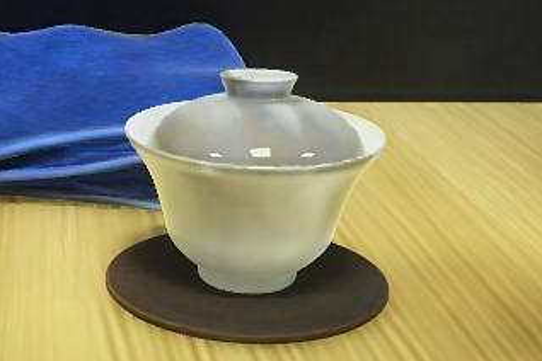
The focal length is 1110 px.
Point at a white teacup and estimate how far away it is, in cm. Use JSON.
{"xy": [230, 213], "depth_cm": 35.4}
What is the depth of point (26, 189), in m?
0.473
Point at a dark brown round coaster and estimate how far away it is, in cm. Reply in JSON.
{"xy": [144, 288], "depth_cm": 38.3}
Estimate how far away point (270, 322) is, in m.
0.361
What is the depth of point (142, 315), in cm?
36.5
